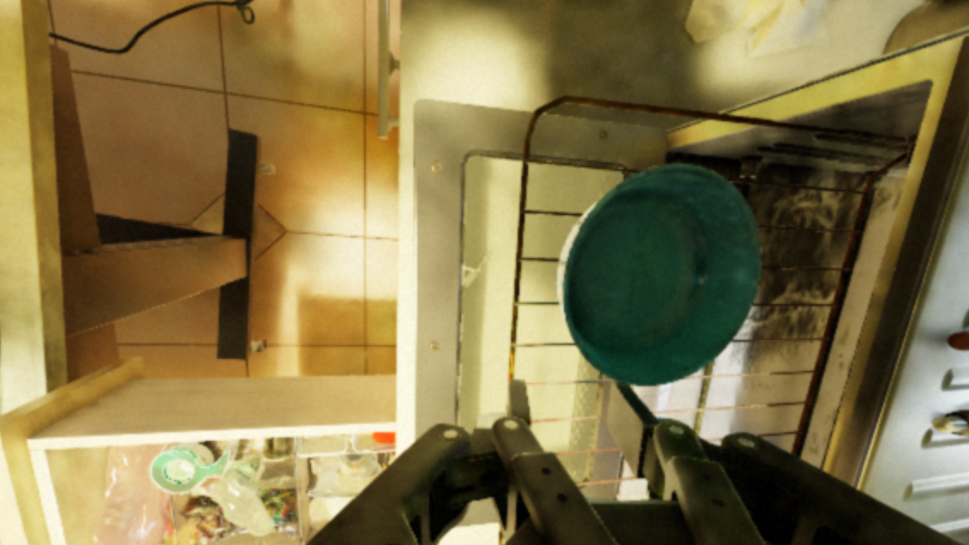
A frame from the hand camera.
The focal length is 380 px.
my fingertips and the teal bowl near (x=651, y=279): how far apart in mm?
It's 115 millimeters.
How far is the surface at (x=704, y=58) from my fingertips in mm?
386 millimeters away.
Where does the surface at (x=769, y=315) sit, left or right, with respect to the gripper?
Easy: right.
